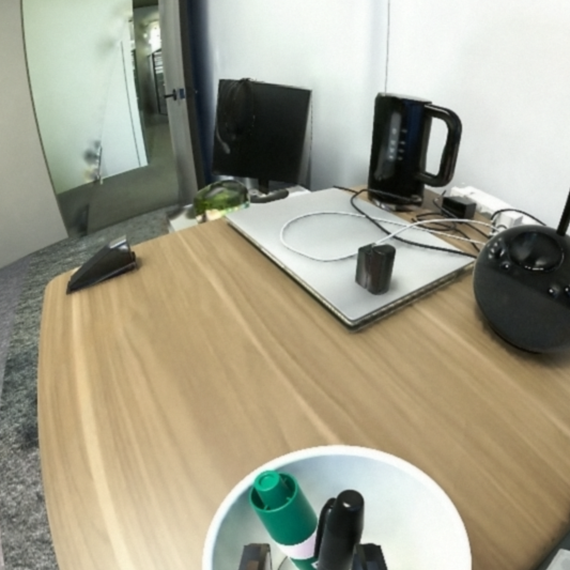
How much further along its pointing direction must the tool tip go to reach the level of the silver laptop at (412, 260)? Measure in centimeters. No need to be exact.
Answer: About 32 cm, forward only.
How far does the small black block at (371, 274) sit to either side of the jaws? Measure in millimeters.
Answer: 64 mm to the right to line up with the small black block at (371, 274).
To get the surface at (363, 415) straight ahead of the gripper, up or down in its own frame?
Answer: For pointing at the surface at (363, 415), the required vertical shift in the tool frame is down.
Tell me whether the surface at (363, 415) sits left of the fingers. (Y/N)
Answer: N
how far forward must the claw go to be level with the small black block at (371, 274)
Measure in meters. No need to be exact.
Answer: Something like 0.26 m.
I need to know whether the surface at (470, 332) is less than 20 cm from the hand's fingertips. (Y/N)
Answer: N
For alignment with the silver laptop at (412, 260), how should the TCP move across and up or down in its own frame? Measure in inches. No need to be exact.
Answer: The alignment correction needed for the silver laptop at (412, 260) in gripper coordinates is 5 in to the right and 4 in up.
